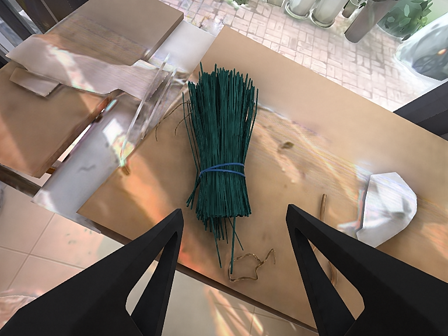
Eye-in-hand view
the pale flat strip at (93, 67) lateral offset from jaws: left: 156 millimeters
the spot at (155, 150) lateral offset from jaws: left: 77 millimeters
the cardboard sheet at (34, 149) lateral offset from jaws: left: 188 millimeters
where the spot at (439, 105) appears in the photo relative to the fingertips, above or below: above
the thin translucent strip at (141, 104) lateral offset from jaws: left: 96 millimeters
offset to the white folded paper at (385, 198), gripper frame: right: 167 millimeters, down: 33 millimeters, forward: 60 millimeters
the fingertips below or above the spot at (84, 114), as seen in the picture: below
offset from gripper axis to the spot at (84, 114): left: 157 millimeters, up: 48 millimeters
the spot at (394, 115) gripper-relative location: right: 240 millimeters, up: 34 millimeters, forward: 169 millimeters
